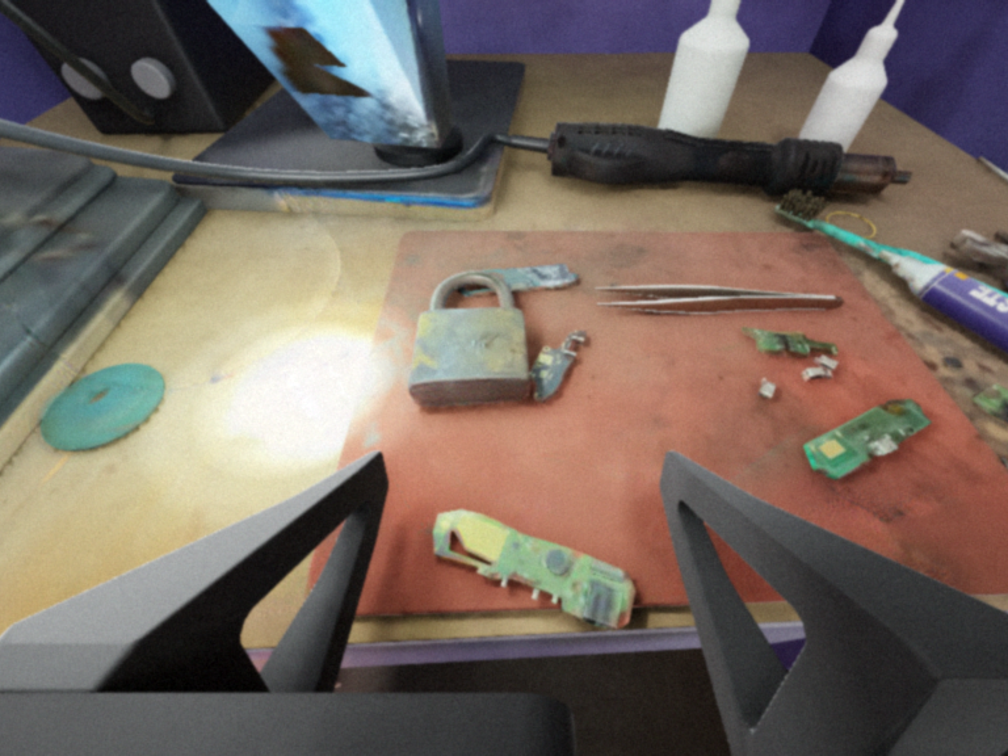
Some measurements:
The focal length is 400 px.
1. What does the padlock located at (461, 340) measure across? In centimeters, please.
about 4.5 centimeters
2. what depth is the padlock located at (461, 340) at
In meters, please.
about 0.161 meters
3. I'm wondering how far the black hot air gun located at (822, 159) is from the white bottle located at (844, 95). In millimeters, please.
about 56 millimeters
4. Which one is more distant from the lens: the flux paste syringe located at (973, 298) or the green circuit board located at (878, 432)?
the flux paste syringe
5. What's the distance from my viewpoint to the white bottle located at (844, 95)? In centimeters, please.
about 25.9 centimeters
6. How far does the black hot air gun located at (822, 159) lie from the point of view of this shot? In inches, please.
about 9.7 inches
